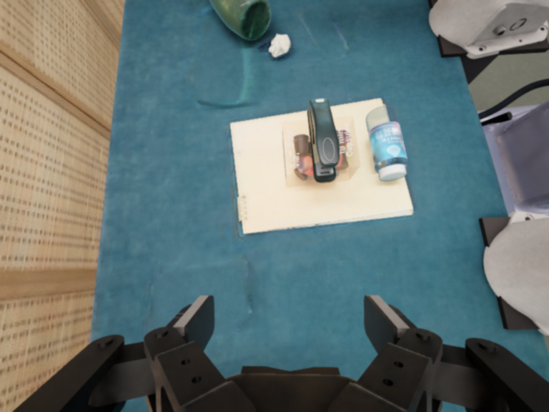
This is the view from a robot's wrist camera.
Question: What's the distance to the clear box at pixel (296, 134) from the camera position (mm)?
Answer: 381 mm from the camera.

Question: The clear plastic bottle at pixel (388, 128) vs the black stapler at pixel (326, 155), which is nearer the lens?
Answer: The black stapler is nearer the lens.

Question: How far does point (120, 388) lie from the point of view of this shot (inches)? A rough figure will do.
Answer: Estimated at 3 in.

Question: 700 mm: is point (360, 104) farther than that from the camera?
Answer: no

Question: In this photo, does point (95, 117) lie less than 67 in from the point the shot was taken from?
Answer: yes

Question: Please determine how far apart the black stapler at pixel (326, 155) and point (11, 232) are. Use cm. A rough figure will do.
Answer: It comes to 69 cm.

